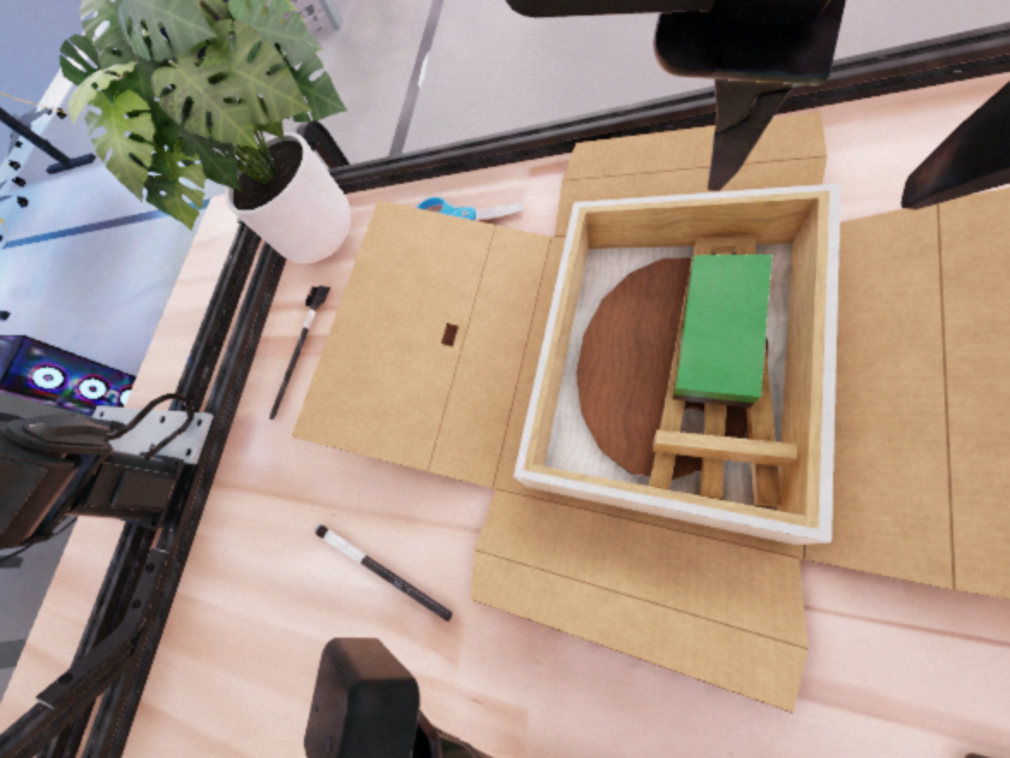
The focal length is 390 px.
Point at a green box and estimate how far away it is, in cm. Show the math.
Pixel: (725, 291)
Opposite edges: (715, 403), (732, 254)
Apparent size = √((732 - 715)² + (403 - 254)²) = 150 px
True size ≈ 9.7 cm
Depth = focal length × true size / apparent size = 390 × 9.7 / 150 = 25.2 cm
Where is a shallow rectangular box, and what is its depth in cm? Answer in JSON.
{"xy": [799, 253], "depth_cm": 25.1}
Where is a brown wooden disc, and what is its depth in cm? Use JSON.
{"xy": [636, 385], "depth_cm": 26.9}
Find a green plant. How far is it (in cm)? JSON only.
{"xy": [275, 207], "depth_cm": 35.2}
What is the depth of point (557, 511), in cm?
26.7
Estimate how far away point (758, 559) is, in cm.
22.2
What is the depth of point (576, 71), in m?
1.558
